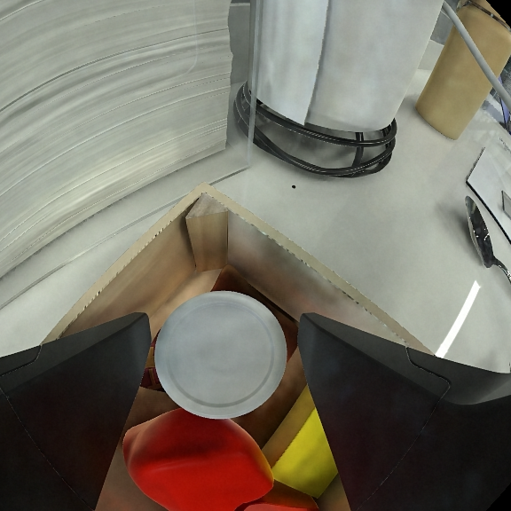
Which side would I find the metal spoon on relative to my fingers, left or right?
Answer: Hmm, right.
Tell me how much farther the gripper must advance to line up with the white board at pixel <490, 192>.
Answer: 5.5 inches more.
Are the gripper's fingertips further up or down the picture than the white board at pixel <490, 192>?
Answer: The gripper's fingertips are further down in the picture.
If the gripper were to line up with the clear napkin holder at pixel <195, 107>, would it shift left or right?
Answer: Left, judging by the image.
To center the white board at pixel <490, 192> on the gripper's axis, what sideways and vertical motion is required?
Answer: Shift 13.7 inches right and 3.1 inches up.
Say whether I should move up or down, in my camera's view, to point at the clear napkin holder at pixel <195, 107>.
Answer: Up, in the image.
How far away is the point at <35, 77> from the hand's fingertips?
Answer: About 5.3 inches straight-line.
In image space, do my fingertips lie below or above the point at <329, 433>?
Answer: The fingertips appear above the point at <329, 433> in the photo.
